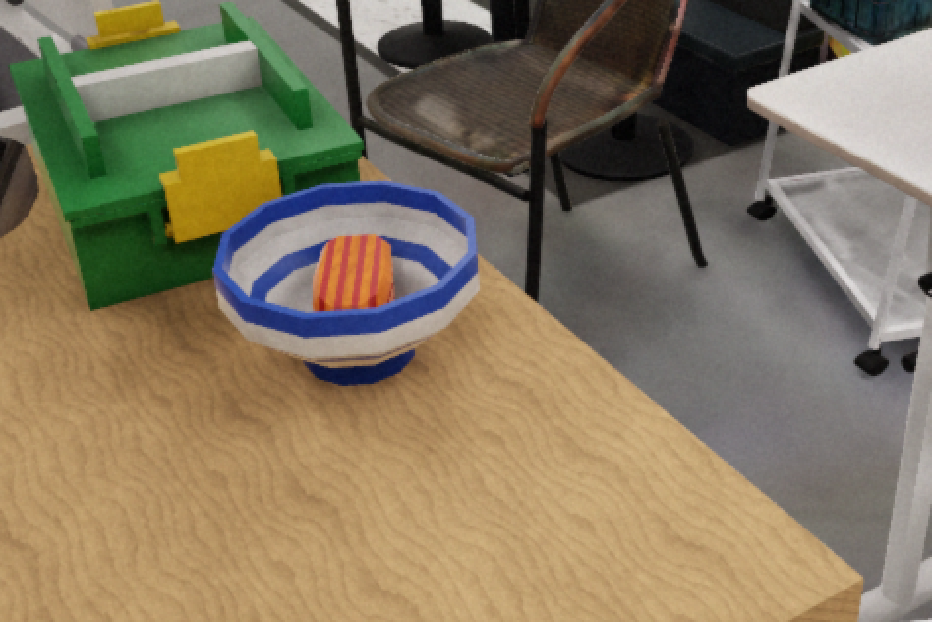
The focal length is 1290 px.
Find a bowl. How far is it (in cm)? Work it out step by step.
Pixel: (250, 276)
Endpoints: (216, 292), (477, 275)
Size in the image = √((477 − 216)² + (292 − 275)²) = 262 px
Real size ≈ 11.3 cm
Distance = focal length × real size ÷ size in the image = 1290 × 11.3 ÷ 262 = 55.6 cm
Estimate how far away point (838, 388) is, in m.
2.04
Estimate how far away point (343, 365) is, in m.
0.56
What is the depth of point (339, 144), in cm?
66.2
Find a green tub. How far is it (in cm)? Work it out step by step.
Pixel: (179, 162)
Endpoints: (45, 184), (316, 86)
Size in the image = √((316 − 45)² + (184 − 86)²) = 288 px
Real size ≈ 14.3 cm
Distance = focal length × real size ÷ size in the image = 1290 × 14.3 ÷ 288 = 64.1 cm
